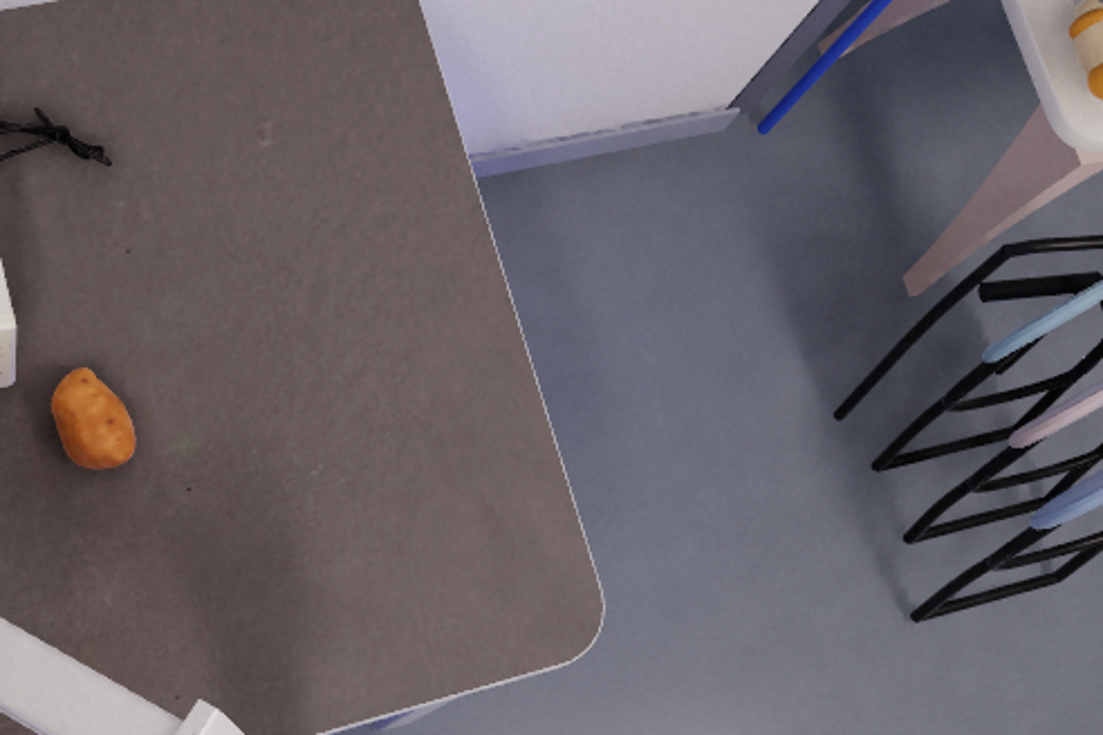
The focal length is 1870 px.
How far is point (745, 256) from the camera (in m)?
2.82
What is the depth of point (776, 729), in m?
2.60
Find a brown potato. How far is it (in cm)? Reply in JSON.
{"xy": [108, 431], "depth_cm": 171.7}
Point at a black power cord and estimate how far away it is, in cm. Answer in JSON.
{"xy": [84, 151], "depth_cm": 180.5}
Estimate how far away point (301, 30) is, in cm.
194.6
